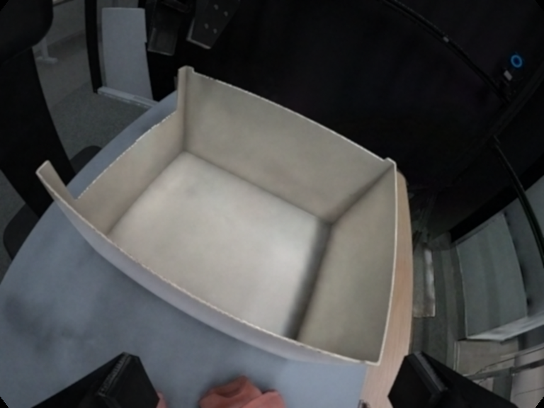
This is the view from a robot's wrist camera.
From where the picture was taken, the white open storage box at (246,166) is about 32.3 cm away.
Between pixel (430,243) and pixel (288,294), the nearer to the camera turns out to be pixel (288,294).
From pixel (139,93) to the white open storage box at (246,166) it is 147.5 cm.
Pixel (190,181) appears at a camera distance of 31.9 cm.
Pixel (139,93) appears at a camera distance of 127.1 cm.
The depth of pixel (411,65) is 79.5 cm.
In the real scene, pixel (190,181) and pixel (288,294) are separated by 20.6 cm, point to point.
